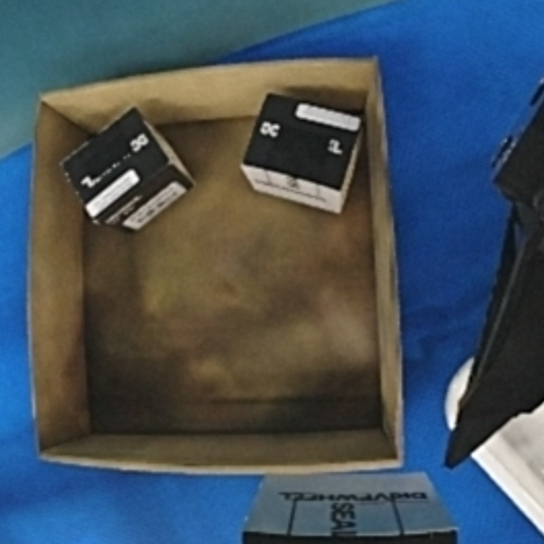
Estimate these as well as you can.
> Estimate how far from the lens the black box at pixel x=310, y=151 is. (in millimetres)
283 millimetres
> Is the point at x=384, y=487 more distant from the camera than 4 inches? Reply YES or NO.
YES
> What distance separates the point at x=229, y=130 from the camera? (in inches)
13.7 inches
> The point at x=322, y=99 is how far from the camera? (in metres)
0.324 metres
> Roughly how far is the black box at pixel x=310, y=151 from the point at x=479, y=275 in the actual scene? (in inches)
5.5 inches
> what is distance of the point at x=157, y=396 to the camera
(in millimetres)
339 millimetres
